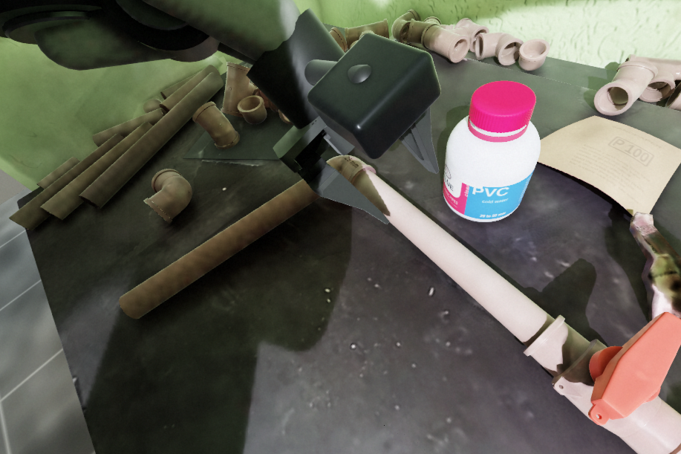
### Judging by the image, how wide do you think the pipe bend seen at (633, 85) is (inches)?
1.3

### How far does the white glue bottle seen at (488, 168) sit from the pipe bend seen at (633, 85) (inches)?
8.8

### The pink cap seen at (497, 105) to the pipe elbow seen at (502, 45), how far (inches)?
11.3

